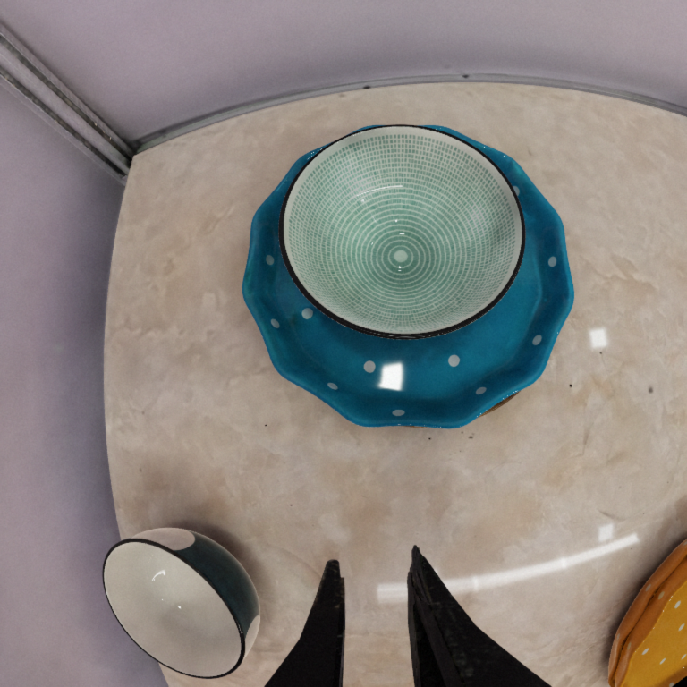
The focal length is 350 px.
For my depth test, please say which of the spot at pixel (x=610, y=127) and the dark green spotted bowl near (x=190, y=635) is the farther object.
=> The spot at pixel (x=610, y=127)
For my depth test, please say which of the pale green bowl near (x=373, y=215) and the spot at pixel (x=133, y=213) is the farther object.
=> The spot at pixel (x=133, y=213)
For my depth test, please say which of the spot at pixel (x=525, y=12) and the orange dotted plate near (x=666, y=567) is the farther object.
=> The spot at pixel (x=525, y=12)
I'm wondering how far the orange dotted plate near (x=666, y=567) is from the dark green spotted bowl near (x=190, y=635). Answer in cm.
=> 37.9 cm
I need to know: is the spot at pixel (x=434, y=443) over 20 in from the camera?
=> No
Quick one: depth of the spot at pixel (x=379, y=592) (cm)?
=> 19.7 cm
